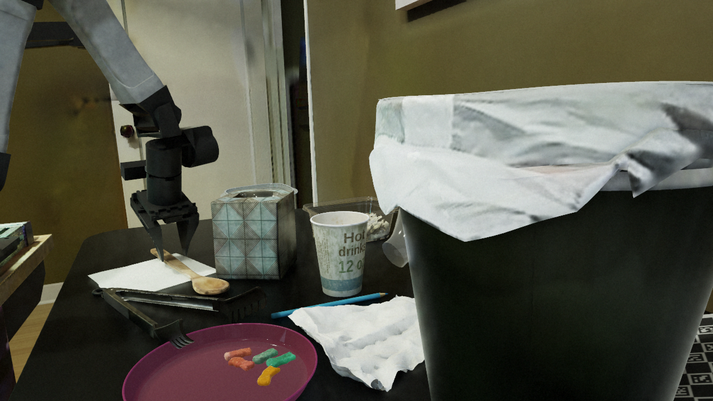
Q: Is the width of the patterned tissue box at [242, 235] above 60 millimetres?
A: Yep.
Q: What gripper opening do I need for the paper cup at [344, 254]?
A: Measured across, the paper cup at [344, 254] comes to 71 millimetres.
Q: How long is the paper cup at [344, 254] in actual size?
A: Measured along its longest side, the paper cup at [344, 254] is about 135 millimetres.
